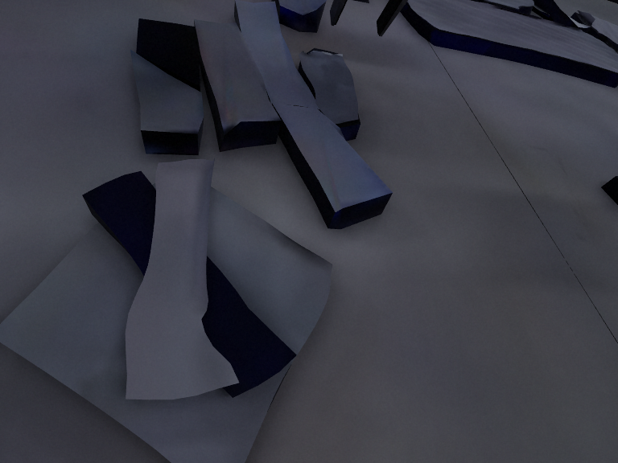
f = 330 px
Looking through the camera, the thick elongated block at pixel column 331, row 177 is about 11.4 inches away.
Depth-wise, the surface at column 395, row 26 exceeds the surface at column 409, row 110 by 7.2 inches.
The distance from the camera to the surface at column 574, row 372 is 10.1 inches.
